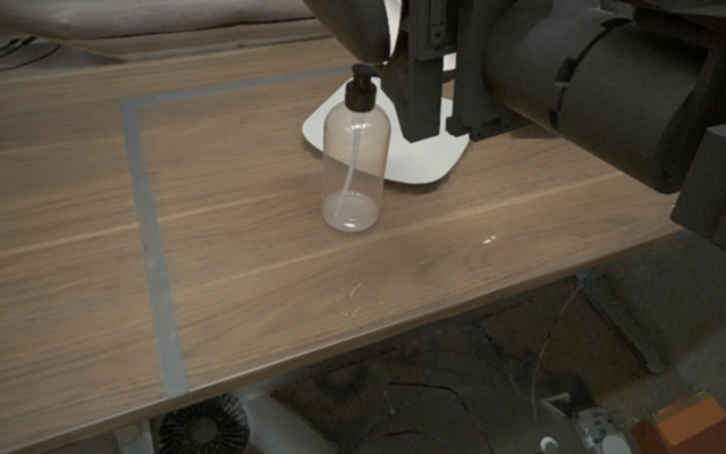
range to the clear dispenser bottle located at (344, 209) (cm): 57
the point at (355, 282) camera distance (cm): 55
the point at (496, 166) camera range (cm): 70
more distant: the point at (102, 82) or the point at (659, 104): point at (102, 82)
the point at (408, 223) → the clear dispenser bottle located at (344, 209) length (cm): 9
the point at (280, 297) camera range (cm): 53
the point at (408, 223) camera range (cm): 62
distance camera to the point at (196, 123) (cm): 71
